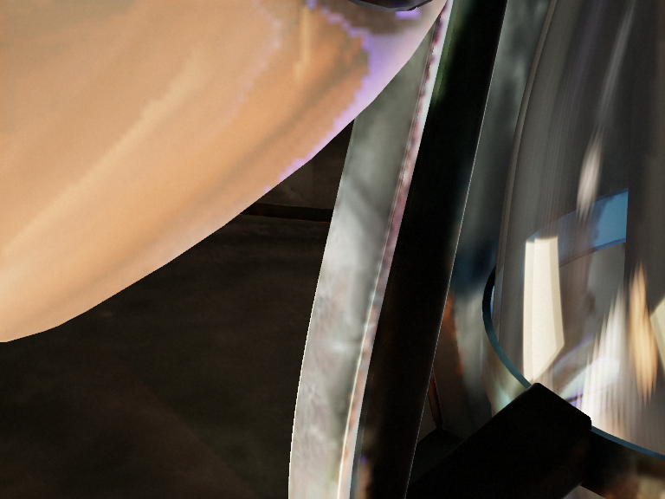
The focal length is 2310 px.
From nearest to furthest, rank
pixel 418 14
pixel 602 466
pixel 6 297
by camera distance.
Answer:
1. pixel 418 14
2. pixel 6 297
3. pixel 602 466

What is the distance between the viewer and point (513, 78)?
0.570m

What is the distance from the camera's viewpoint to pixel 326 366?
46.9 centimetres

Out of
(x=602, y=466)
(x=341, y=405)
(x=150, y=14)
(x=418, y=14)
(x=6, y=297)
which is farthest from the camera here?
(x=602, y=466)

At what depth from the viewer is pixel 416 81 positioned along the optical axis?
44.3 centimetres

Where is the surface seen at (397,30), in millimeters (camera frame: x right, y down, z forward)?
(7, -25, 261)

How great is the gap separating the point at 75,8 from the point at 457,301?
0.344 meters

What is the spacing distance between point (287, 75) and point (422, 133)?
0.192 meters

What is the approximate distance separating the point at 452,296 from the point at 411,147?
0.138 meters

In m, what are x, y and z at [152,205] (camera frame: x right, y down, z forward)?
(-0.021, -0.005, 0.273)

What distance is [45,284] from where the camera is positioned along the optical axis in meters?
0.286

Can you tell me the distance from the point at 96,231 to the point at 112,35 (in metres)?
0.036

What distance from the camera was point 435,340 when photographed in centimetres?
46.8

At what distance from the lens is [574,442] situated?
504mm

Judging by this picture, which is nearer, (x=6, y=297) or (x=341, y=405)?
(x=6, y=297)

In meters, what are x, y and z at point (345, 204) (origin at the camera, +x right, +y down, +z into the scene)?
(0.003, -0.009, 0.462)

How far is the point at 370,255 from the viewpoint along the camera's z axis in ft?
1.494

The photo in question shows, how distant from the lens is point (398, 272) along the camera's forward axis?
0.456 metres

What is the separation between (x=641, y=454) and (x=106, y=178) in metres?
0.255

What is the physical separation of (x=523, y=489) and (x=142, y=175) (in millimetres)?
250

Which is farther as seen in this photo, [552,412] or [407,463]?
[552,412]

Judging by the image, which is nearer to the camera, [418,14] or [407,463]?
[418,14]

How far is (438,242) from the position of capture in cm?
45.9
